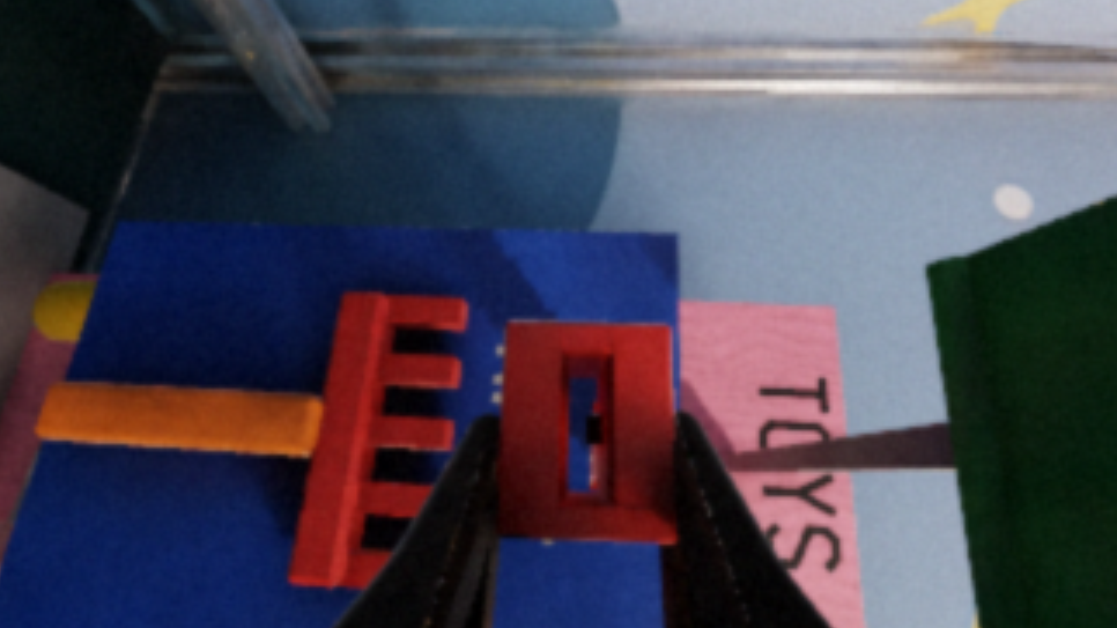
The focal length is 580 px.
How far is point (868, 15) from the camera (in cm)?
39.3
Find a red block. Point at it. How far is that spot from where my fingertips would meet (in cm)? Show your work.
Where the fingertips would meet: at (581, 446), depth ≈ 10.4 cm
Red block: at (529, 473), depth ≈ 8.9 cm
Ahead = object depth - fingertip depth = 8.9 - 10.4 = -1.5 cm
Right of the fingertips ≈ -0.9 cm
Down from the fingertips ≈ 0.0 cm
Distance = sqrt(ahead^2 + right^2 + down^2) = sqrt((-1.5)^2 + (-0.9)^2 + 0.0^2) = 1.7 cm
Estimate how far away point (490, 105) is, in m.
0.44
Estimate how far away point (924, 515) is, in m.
0.32
